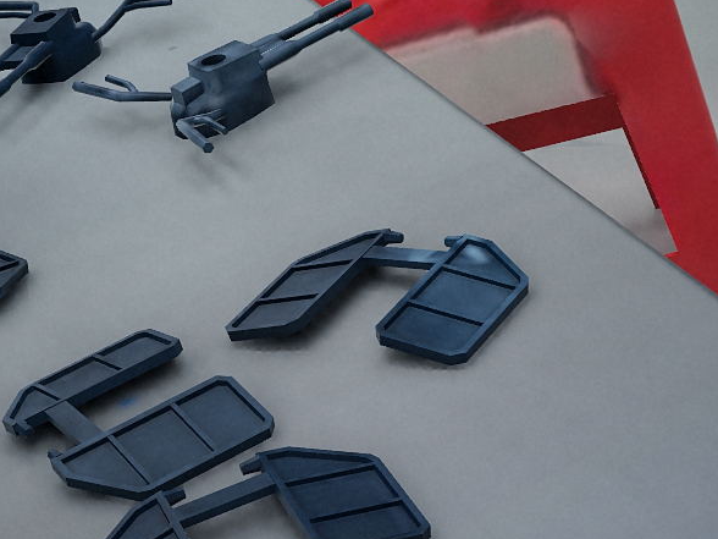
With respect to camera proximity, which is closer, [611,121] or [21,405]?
[21,405]

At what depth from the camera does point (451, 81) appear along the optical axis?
5.418 ft

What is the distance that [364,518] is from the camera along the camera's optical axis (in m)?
0.451

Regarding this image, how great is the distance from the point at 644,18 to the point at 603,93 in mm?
60

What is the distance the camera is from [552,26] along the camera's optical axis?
1.640 m

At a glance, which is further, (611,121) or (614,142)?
(614,142)

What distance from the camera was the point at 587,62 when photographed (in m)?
1.651

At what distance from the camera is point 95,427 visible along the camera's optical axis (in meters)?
0.500

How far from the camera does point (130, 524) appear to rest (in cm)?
46.7

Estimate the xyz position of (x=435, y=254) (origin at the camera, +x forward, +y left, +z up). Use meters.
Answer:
(0.533, -0.017, 0.003)

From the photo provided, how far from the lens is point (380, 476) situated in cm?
46.6

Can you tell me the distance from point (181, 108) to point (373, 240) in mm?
114

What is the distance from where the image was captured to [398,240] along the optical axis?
546 mm

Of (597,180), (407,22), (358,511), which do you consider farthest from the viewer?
(597,180)

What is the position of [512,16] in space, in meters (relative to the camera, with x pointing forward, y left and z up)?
(1.636, -0.107, 0.177)

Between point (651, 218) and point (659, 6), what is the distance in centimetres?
44.9

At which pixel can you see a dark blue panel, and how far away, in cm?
[163, 463], 48.8 cm

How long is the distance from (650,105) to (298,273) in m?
1.141
